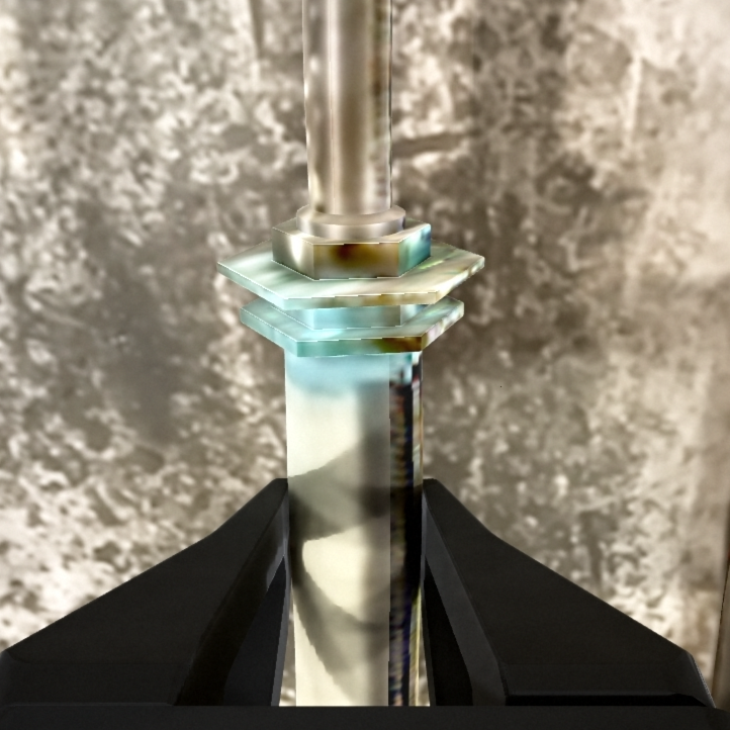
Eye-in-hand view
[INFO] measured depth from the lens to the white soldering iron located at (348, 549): 0.147m
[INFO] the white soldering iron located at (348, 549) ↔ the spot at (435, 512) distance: 0.019m
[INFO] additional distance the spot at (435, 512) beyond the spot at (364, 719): 0.056m
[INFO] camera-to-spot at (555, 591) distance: 0.103m
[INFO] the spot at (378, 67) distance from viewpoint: 0.125m
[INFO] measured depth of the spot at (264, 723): 0.080m
